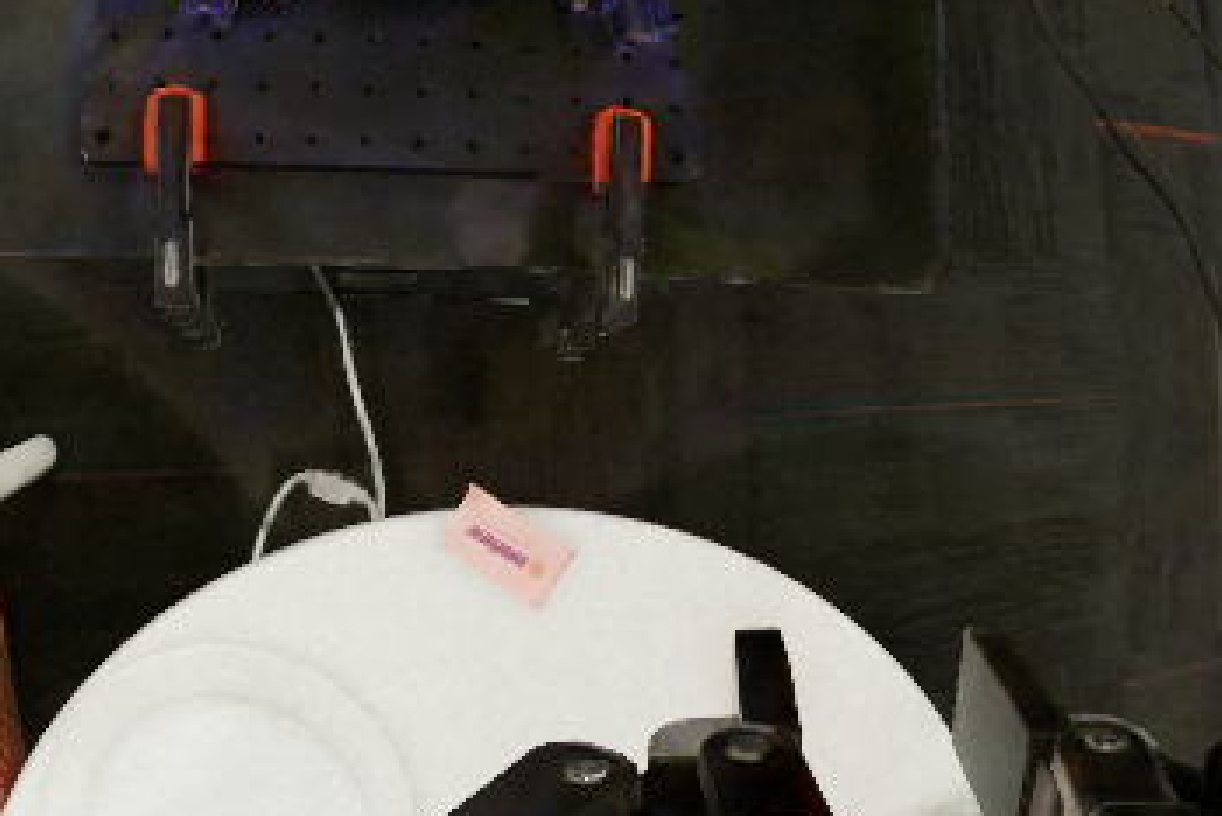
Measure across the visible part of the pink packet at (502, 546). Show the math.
True size ~ 6.0 cm
Edge pixels: (454, 514), (556, 581)
Size in pixels = sqrt((556 - 454)**2 + (581 - 514)**2) = 122 px
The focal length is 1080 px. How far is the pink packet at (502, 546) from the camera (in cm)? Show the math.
Distance from the camera = focal length * true size / size in pixels = 1080 * 6.0 / 122 = 53.1 cm
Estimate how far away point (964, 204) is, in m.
1.487
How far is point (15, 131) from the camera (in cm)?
42.6
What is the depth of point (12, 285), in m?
1.052
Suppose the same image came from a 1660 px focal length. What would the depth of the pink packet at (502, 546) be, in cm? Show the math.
Distance from the camera = focal length * true size / size in pixels = 1660 * 6.0 / 122 = 81.6 cm
